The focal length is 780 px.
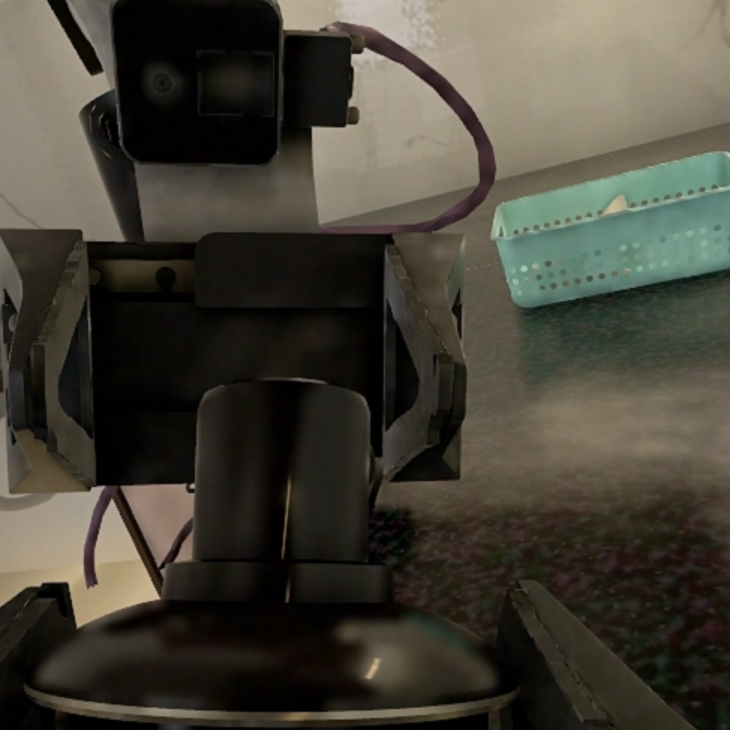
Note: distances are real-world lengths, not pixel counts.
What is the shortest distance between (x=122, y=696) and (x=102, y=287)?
0.165m

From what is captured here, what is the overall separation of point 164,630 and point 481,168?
0.958 feet

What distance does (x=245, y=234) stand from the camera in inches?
8.14

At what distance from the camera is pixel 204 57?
20.1 cm

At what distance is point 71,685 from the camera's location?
0.069 meters

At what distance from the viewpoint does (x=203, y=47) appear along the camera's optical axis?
0.189m

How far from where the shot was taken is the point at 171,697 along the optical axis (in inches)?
2.54

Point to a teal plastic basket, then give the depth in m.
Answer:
(655, 242), 0.814 m

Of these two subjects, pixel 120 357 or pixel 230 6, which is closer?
pixel 230 6

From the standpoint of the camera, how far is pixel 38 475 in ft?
0.557

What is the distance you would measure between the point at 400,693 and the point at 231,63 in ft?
0.578

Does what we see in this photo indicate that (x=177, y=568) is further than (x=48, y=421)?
No

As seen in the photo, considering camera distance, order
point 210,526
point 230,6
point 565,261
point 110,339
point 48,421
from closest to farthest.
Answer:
point 210,526, point 48,421, point 230,6, point 110,339, point 565,261

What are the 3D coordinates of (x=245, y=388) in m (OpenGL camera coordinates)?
(-0.014, -0.003, -0.090)

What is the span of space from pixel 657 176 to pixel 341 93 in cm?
82.5

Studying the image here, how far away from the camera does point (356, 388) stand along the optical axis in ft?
0.724

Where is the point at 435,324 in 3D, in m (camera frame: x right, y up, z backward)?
(0.014, 0.008, -0.156)

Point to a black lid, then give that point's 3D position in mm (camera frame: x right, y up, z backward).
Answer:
(278, 615), at (-9, -24, -75)

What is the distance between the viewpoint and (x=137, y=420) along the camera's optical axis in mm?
206
